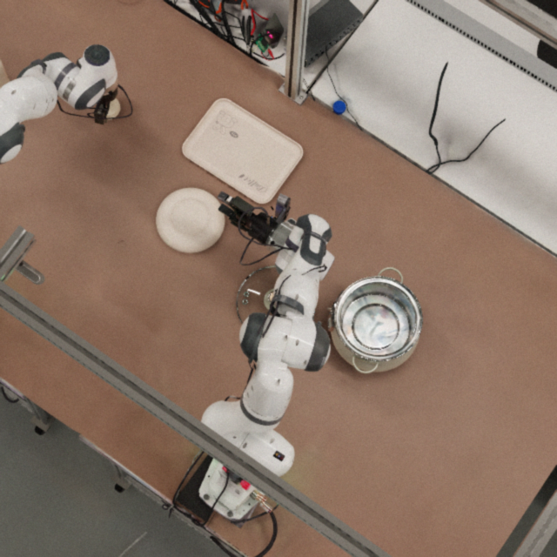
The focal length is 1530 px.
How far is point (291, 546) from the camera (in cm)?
410.8
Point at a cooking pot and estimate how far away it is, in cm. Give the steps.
Location: (384, 312)
Opposite edges: (355, 281), (398, 366)
Span in pixels = sqrt((398 - 355)^2 + (366 - 281)^2) = 95 px
Actual span ≈ 26.1 cm
Distance from the camera = focal length * actual span / span in pixels = 1530 * 26.1 / 95 = 420.3 cm
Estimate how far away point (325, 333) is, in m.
3.637
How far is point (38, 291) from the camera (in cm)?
430.5
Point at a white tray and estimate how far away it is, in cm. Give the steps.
Location: (255, 171)
Opposite edges: (199, 122), (286, 178)
Span in pixels = sqrt((286 - 199)^2 + (178 - 122)^2) = 103 px
Actual span ≈ 30.6 cm
Distance from the camera = focal length * actual span / span in pixels = 1530 * 30.6 / 103 = 454.5 cm
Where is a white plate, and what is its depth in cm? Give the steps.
Location: (192, 230)
Opposite edges: (156, 220), (224, 220)
Span in pixels = 224 - 156 = 68 px
Actual span ≈ 19.5 cm
Distance from the camera = focal length * actual span / span in pixels = 1530 * 19.5 / 68 = 438.8 cm
